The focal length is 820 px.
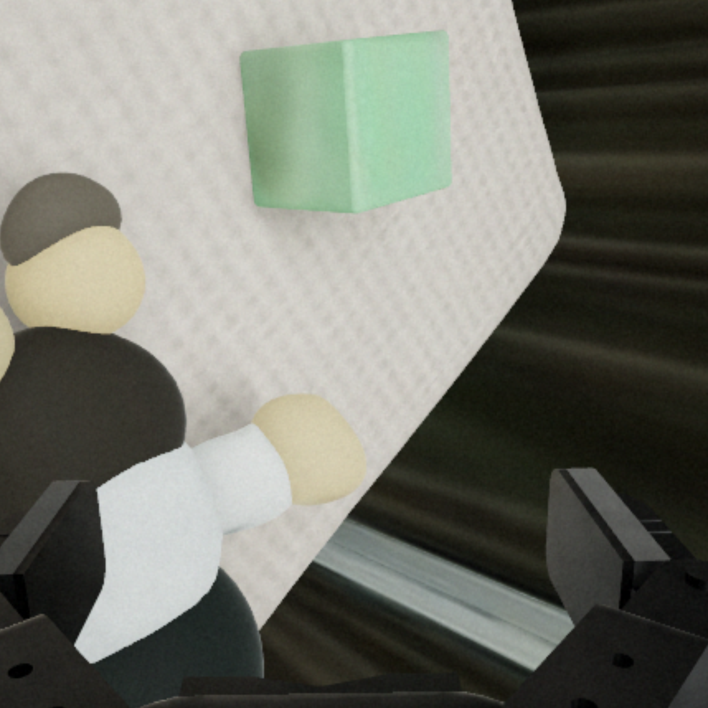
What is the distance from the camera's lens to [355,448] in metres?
0.269

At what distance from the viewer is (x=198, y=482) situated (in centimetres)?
23.7

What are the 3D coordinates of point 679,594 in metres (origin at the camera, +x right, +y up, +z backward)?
(0.040, -0.030, -0.103)

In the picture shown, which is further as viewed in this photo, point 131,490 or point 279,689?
point 131,490

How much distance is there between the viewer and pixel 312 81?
10.65 inches

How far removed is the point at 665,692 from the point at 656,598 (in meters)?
0.027

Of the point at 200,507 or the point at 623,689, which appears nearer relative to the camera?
the point at 623,689

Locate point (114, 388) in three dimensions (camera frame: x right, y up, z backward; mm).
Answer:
(-64, -9, -213)

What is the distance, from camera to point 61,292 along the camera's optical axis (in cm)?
21.0

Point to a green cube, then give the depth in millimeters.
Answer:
[345, 152], 269 millimeters

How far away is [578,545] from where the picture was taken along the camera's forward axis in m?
0.134

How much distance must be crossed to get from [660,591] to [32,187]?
6.91 inches

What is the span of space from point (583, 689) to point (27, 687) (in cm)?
5.4

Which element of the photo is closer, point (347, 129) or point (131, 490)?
point (131, 490)

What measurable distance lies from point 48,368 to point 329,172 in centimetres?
11.9

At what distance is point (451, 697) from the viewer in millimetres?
85

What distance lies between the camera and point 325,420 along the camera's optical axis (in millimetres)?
263

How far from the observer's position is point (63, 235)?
0.690 feet
